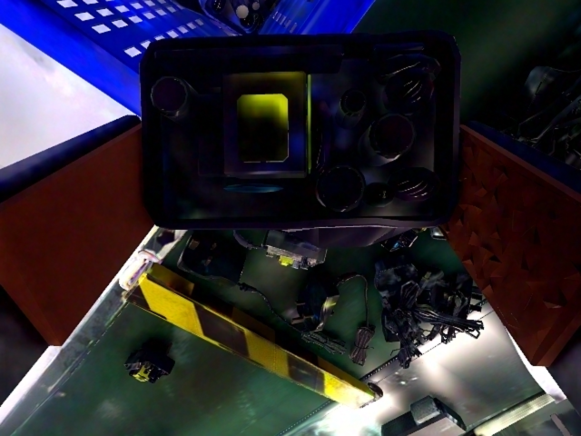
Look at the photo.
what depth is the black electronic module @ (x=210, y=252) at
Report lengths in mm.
371 millimeters.
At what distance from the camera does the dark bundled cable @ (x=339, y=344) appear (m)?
0.480 meters.
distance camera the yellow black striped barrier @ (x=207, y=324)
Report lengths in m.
0.424 meters.
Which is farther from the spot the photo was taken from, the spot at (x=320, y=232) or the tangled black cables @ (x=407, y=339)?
The tangled black cables @ (x=407, y=339).
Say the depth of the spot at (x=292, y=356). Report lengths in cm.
47.0 centimeters.
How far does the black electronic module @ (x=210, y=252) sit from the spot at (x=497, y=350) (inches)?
20.0 inches.
